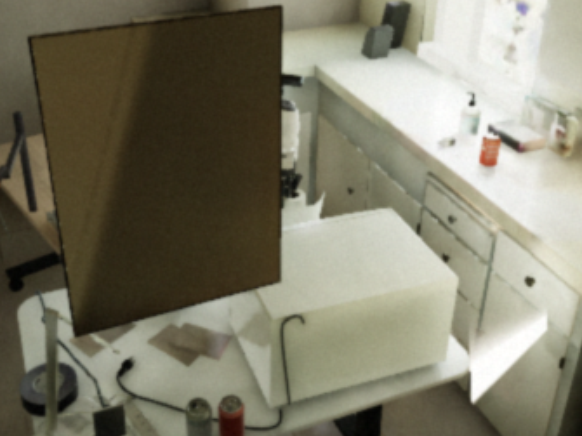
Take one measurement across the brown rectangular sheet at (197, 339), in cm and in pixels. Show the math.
Actual size ≈ 15.6 cm
Endpoints: (177, 333), (225, 348)
Apparent size = √((225 − 177)² + (348 − 333)²) = 50 px
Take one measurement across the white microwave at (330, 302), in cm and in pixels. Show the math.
Actual size ≈ 64.5 cm
Endpoints: (233, 329), (451, 270)
Apparent size = √((451 − 233)² + (329 − 270)²) = 226 px
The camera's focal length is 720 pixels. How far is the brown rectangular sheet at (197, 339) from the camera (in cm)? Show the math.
Distance = focal length × actual size ÷ apparent size = 720 × 15.6 ÷ 50 = 224.6 cm
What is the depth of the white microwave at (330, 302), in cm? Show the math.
Distance = focal length × actual size ÷ apparent size = 720 × 64.5 ÷ 226 = 205.5 cm
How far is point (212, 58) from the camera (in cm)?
132.5
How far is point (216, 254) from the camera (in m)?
1.526
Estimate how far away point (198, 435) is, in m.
1.777
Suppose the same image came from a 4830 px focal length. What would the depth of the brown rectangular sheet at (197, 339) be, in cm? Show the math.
Distance = focal length × actual size ÷ apparent size = 4830 × 15.6 ÷ 50 = 1507.0 cm
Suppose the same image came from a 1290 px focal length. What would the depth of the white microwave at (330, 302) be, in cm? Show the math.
Distance = focal length × actual size ÷ apparent size = 1290 × 64.5 ÷ 226 = 368.2 cm
